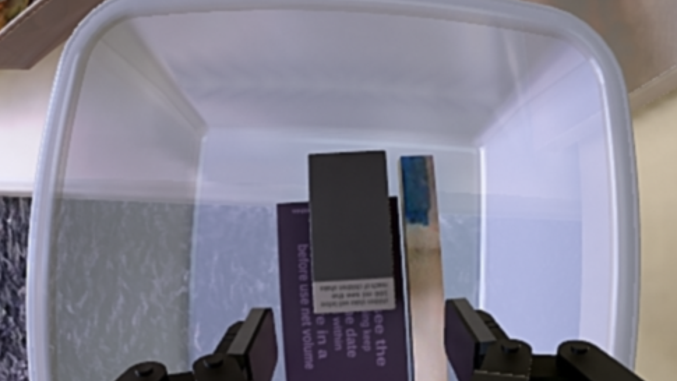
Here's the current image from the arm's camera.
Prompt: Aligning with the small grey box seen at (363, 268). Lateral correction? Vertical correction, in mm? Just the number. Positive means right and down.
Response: (3, -10)

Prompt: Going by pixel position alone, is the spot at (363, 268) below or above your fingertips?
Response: above

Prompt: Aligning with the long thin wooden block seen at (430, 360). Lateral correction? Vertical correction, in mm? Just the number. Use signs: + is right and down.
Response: (38, 46)

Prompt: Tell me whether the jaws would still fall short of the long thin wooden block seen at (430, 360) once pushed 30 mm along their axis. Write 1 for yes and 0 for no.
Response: 1

